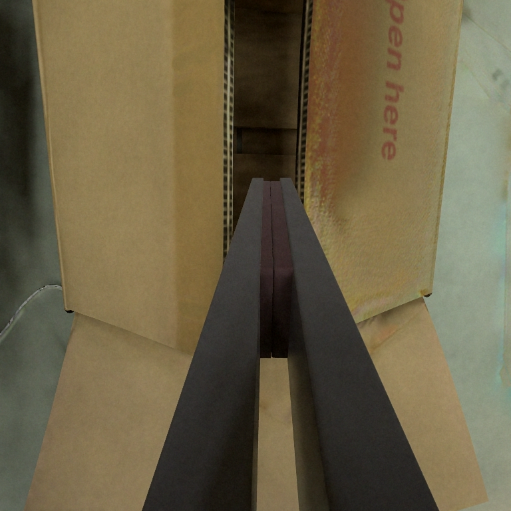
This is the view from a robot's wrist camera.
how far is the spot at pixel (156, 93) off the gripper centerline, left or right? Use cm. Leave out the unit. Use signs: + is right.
-5.7

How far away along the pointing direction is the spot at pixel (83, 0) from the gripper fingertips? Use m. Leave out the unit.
0.120

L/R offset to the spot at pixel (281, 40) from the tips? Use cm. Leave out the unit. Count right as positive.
1.6

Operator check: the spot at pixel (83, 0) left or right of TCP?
left

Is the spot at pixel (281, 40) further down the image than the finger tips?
no

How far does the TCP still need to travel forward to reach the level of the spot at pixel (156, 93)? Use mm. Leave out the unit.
76

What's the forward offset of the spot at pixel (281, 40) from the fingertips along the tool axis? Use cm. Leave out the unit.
39.1

